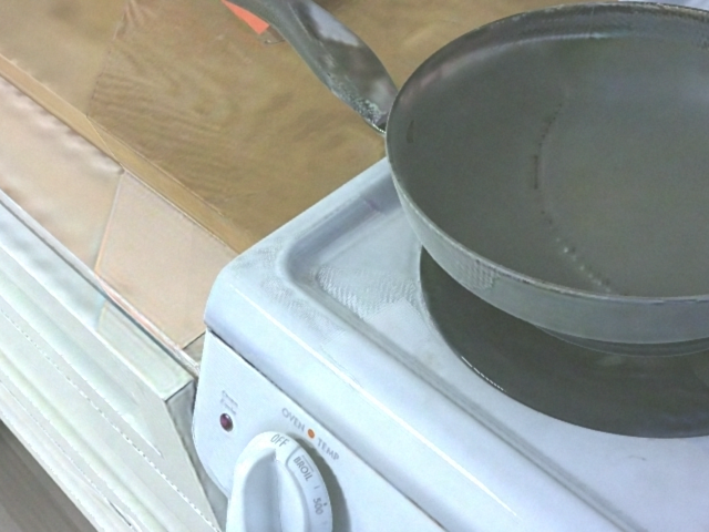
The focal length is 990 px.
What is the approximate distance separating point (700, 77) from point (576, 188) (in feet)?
0.309

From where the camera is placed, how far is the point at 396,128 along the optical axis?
444 millimetres

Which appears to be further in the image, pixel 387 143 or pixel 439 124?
pixel 439 124

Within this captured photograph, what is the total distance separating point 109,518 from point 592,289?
906 millimetres

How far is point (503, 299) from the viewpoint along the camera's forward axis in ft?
1.260

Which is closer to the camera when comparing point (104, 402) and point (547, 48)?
point (547, 48)

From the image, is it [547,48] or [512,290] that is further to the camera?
[547,48]

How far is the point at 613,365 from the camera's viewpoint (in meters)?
0.445

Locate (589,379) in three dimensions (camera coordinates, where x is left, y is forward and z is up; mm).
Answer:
(-98, 413, -47)

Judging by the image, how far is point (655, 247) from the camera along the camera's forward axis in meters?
0.432

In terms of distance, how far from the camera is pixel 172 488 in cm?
63.6

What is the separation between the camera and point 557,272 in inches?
16.77

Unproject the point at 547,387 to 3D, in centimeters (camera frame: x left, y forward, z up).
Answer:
(-7.9, 40.8, -5.0)

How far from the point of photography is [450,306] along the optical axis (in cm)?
44.4

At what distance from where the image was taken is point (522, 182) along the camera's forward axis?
0.469 meters

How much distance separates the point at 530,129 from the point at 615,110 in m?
0.045

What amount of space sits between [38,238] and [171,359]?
5.40 inches
